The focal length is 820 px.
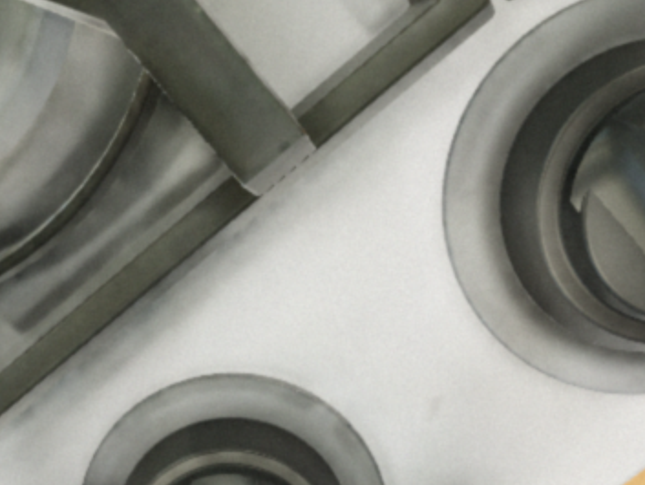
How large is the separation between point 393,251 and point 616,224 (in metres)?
0.031

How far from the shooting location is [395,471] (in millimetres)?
129

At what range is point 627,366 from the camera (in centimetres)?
12.6

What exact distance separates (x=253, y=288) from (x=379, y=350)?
0.022m

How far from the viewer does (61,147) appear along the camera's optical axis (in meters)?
0.119

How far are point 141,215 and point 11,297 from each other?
0.078 ft

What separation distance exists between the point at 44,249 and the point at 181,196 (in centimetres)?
2.2

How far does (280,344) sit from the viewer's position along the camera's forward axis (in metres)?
0.125

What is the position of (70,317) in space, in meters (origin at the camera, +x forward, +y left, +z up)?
(0.112, 0.035, -0.010)

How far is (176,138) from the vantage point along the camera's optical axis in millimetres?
120

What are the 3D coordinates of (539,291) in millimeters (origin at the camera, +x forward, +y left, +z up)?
(119, -31, -7)

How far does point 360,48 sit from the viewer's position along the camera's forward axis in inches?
4.70

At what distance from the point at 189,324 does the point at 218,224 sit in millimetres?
21

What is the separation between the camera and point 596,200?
0.355 feet

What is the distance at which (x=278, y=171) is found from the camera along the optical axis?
0.107 m

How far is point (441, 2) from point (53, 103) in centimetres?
5.6

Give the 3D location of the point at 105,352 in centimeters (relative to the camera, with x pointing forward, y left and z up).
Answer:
(12.4, 3.3, -1.7)

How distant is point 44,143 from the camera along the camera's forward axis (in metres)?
0.119
